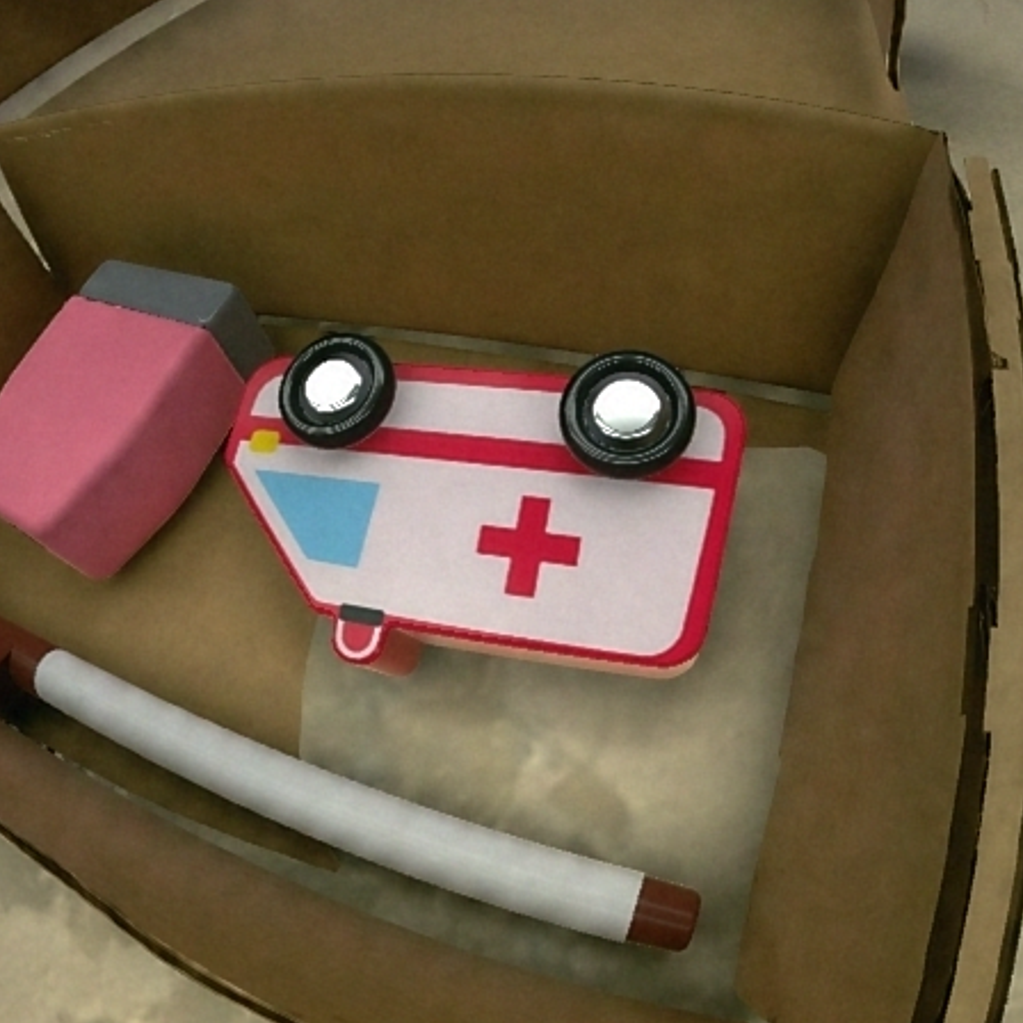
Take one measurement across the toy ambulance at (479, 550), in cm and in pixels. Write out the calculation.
Actual size ~ 3.6 cm
Edge pixels: (473, 650), (490, 370)
Size in the image = sqrt((490 - 473)**2 + (650 - 370)**2) = 281 px
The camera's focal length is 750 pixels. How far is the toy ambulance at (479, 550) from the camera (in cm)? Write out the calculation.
Depth = focal length * actual size / size in the image = 750 * 3.6 / 281 = 9.6 cm
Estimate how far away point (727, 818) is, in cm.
9.1
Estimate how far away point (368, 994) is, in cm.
5.1
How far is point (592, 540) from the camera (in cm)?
8.9
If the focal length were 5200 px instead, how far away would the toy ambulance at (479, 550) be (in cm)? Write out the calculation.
Depth = focal length * actual size / size in the image = 5200 * 3.6 / 281 = 66.6 cm
